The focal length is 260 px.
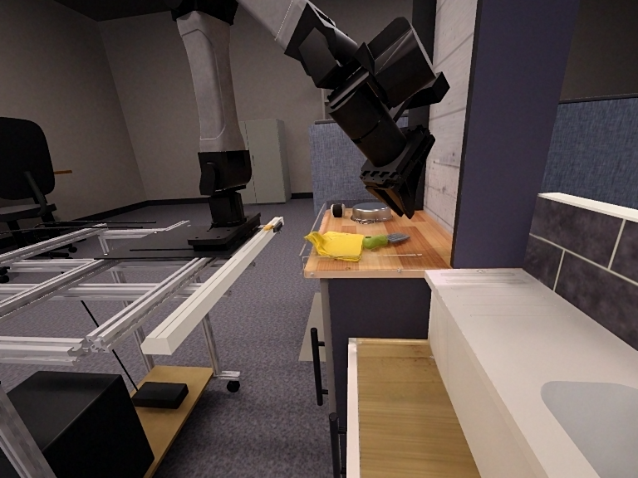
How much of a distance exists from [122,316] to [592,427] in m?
0.436

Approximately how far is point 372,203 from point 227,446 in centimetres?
77.0

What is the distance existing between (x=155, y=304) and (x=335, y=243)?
0.901ft

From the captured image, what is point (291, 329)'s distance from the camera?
1.182 m

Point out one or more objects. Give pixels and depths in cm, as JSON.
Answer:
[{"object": "silver metal pot", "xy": [361, 209], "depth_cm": 58.4}]

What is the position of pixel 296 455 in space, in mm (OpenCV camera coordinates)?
(-61, 573, 694)

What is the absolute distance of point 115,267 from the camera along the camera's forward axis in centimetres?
51.7

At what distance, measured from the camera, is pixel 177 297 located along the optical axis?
38.8 centimetres

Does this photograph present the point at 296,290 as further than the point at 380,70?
Yes

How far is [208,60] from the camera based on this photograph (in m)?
0.405

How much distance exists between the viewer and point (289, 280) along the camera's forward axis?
1640 mm

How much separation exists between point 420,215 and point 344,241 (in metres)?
0.256

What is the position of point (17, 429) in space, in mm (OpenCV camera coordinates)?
(-407, 257, 353)

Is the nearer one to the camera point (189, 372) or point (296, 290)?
point (189, 372)

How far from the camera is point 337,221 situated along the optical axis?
613 mm

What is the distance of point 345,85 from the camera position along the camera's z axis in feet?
1.024

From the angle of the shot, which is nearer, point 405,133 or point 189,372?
point 405,133

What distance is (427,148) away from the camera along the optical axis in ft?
1.227
